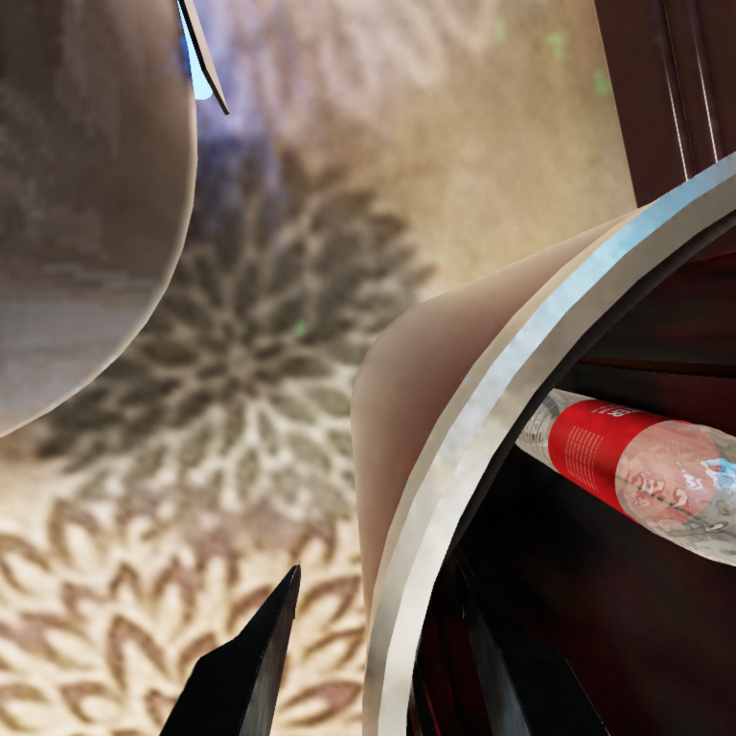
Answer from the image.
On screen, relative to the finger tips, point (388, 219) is higher.
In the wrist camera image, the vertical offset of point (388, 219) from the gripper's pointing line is 17.0 cm up.
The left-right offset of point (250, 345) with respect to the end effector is 10.7 cm left.
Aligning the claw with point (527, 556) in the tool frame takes 11.9 cm right and 9.8 cm down.
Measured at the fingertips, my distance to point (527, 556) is 20.3 cm.
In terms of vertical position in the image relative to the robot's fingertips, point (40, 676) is further down.
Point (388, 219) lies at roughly 27.6 cm from the camera.
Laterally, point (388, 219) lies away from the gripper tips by 1.6 cm right.
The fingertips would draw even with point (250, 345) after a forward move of 19.1 cm.
